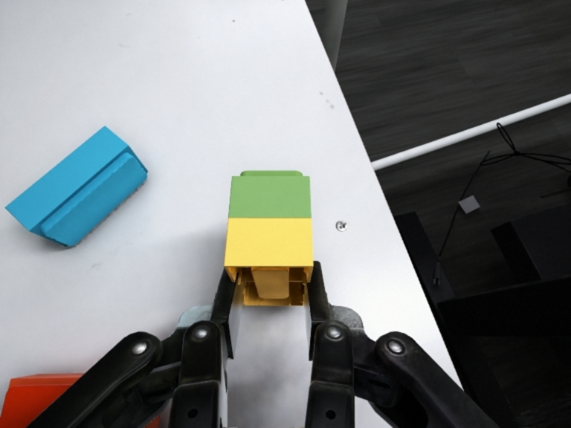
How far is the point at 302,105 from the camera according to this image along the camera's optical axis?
0.234 metres

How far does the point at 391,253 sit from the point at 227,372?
0.114m

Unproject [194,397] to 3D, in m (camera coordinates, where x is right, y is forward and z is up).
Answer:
(-0.023, 0.086, -0.047)

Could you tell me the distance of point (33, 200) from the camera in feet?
0.552

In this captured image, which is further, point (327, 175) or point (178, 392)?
point (327, 175)

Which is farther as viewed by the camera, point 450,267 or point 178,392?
point 450,267

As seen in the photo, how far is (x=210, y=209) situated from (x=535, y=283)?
618mm

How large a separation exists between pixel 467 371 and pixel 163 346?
3.229ft

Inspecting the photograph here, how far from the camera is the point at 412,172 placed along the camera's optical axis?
117.5 cm

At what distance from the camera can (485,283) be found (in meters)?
1.050

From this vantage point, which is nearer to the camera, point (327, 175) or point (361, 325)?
point (361, 325)

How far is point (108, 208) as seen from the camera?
0.638 ft

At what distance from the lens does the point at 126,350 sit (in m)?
0.104

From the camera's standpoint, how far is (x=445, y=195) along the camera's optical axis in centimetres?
114.8

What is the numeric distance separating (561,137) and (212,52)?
1488mm

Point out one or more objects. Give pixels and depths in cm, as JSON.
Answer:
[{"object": "green toy block", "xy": [287, 192], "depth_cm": 13.2}, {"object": "yellow toy brick", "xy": [271, 282], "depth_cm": 14.2}, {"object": "blue toy block", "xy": [47, 204], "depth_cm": 16.8}]

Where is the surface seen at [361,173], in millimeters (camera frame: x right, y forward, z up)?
(50, 218, 26)

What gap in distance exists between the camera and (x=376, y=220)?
207mm
